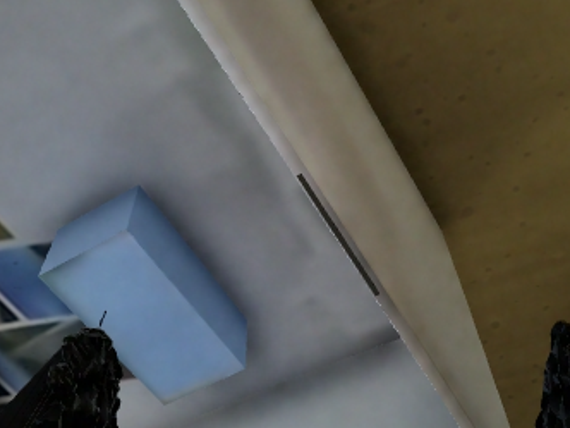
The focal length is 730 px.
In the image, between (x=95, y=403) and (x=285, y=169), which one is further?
(x=285, y=169)

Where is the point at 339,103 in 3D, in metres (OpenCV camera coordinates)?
(0.015, -0.030, 0.197)

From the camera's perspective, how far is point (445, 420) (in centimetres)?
22.5

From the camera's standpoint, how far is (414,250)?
0.655 ft

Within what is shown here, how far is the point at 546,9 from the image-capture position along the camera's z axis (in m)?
0.260

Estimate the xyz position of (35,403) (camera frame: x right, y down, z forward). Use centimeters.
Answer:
(-3.0, 2.3, 9.0)

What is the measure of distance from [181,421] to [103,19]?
16.3cm

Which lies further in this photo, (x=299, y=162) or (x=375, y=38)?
(x=375, y=38)

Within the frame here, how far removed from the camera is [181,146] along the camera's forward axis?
0.742 feet

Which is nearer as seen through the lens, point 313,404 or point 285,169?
point 285,169

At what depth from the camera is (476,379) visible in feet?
0.635

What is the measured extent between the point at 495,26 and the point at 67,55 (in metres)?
0.149

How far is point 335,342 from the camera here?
267 mm

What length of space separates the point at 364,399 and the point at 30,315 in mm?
123

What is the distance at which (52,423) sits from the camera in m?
0.086

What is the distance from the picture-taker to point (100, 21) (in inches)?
8.06
